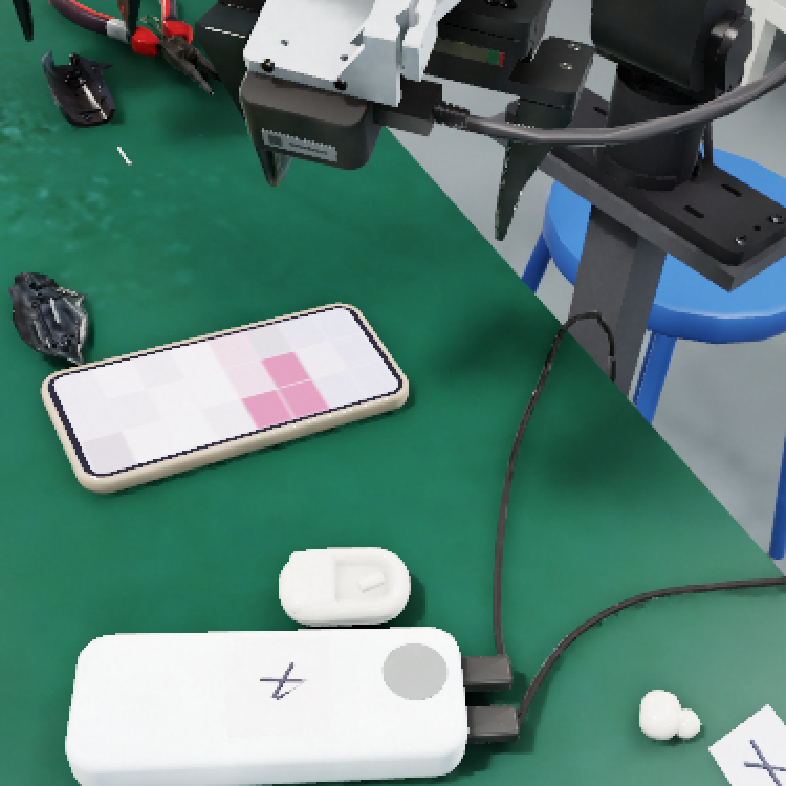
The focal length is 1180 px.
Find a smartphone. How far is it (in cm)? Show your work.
Position in the image: (151, 395)
Edge pixels: (60, 439), (383, 344)
Span in pixels = sqrt((383 - 60)**2 + (439 - 344)**2) = 337 px
True span ~ 16.9 cm
Depth = focal length * true span / span in pixels = 1180 * 16.9 / 337 = 59.2 cm
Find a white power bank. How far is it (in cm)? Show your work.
Position in the image: (388, 724)
Edge pixels: (69, 715), (464, 696)
Span in pixels = sqrt((464 - 69)**2 + (715 - 696)**2) = 395 px
True span ~ 15.0 cm
Depth = focal length * true span / span in pixels = 1180 * 15.0 / 395 = 44.8 cm
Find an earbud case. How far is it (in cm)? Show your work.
Position in the image: (304, 594)
Edge pixels: (279, 589), (408, 584)
Span in pixels = sqrt((408 - 279)**2 + (589 - 584)**2) = 129 px
True span ~ 5.5 cm
Depth = focal length * true span / span in pixels = 1180 * 5.5 / 129 = 50.3 cm
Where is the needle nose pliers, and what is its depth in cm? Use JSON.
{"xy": [175, 51], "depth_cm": 80.1}
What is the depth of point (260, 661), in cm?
47.2
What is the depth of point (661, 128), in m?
0.386
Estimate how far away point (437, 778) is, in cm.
47.8
